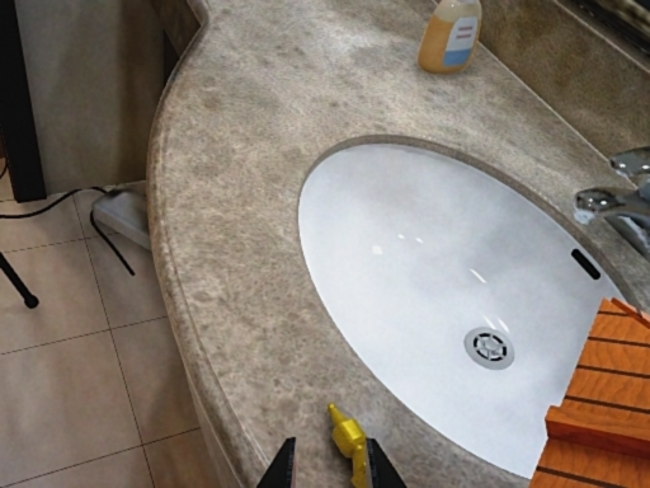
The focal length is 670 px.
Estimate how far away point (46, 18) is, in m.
1.453
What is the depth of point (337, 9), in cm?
104.8
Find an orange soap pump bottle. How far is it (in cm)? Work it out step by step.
Location: (444, 33)
Opposite edges: (425, 29), (477, 42)
Apparent size = sqrt((477 - 425)^2 + (42 - 29)^2) = 54 px
True size ≈ 7.8 cm
Distance = focal length * true size / apparent size = 670 * 7.8 / 54 = 96.8 cm
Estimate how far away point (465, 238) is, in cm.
88.3
